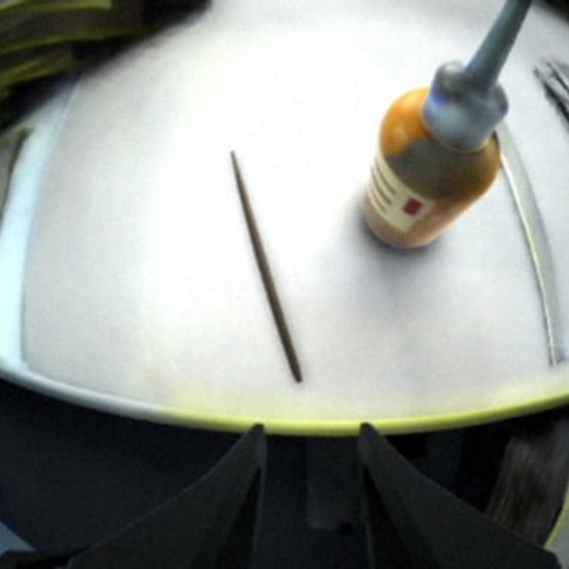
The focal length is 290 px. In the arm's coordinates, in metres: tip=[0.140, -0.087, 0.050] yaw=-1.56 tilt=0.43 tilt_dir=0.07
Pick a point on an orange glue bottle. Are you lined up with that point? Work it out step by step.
Orange glue bottle: pixel (396, 203)
Going straight down, the gripper lands at: (315, 375)
Error right in the picture ≈ 0.045 m
Error up in the picture ≈ 0.101 m
Picture right, in the arm's axes = (cos(yaw), sin(yaw)) = (cos(-1.56), sin(-1.56)) = (0.011, -1.000)
Picture up, in the arm's axes = (-sin(yaw), cos(yaw)) = (1.000, 0.011)
Move = error right × picture right + error up × picture up = 0.045 × (0.011, -1.000) + 0.101 × (1.000, 0.011) = (0.101, -0.044) m
Target = tip + move = (0.140, -0.087) + (0.101, -0.044) = (0.241, -0.131) m
Distance to move = √(0.101² + (-0.044)²) = 0.110 m
Lined up (within 0.02 m)? 0.110 ≥ 0.02, so no
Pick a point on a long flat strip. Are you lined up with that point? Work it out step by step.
Long flat strip: pixel (513, 171)
Going straight down, the gripper lands at: (315, 375)
Error right in the picture ≈ 0.187 m
Error up in the picture ≈ 0.169 m
Picture right, in the arm's axes = (cos(yaw), sin(yaw)) = (cos(-1.56), sin(-1.56)) = (0.011, -1.000)
Picture up, in the arm's axes = (-sin(yaw), cos(yaw)) = (1.000, 0.011)
Move = error right × picture right + error up × picture up = 0.187 × (0.011, -1.000) + 0.169 × (1.000, 0.011) = (0.171, -0.185) m
Target = tip + move = (0.140, -0.087) + (0.171, -0.185) = (0.311, -0.272) m
Distance to move = √(0.171² + (-0.185)²) = 0.252 m
Lined up (within 0.02 m)? 0.252 ≥ 0.02, so no
